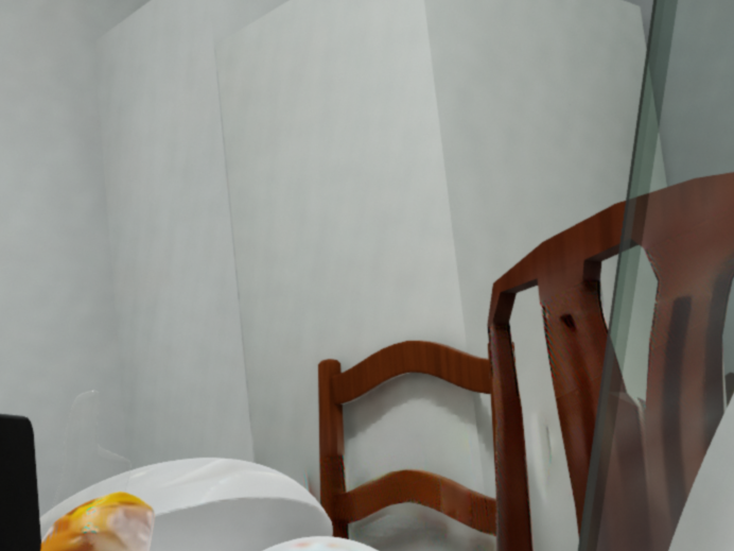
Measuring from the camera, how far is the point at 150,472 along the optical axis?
0.518 metres

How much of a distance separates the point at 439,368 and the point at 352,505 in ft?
0.995

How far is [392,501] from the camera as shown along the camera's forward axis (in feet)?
4.923

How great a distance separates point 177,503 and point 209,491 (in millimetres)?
20

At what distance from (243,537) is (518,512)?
27.8 cm

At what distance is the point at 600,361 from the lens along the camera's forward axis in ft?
2.391

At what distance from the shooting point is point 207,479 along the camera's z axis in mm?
514

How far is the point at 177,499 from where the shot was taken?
497 millimetres

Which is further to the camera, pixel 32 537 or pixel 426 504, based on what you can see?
pixel 426 504

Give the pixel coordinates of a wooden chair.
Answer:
(438, 365)

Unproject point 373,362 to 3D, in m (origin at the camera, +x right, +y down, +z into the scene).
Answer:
(0.012, 0.151, 1.586)

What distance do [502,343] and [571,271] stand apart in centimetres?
11.9

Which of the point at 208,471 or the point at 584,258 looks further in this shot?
the point at 584,258

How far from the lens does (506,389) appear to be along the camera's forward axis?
83.9 cm

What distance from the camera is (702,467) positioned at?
114 mm

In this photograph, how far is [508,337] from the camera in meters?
0.856

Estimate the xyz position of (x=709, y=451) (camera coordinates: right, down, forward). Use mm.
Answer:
(43, 22, 113)
